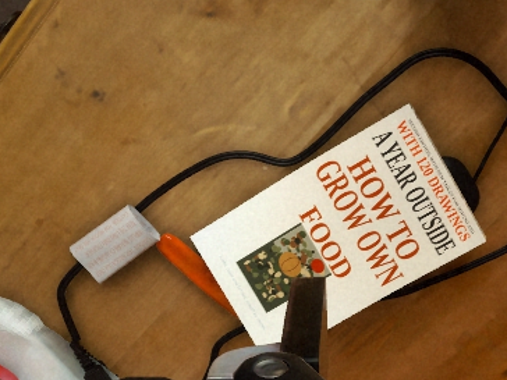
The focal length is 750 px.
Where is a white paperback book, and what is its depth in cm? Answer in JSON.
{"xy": [348, 219], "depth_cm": 50.8}
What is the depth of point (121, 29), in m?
0.473
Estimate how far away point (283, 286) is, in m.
0.521
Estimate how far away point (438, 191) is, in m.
0.498
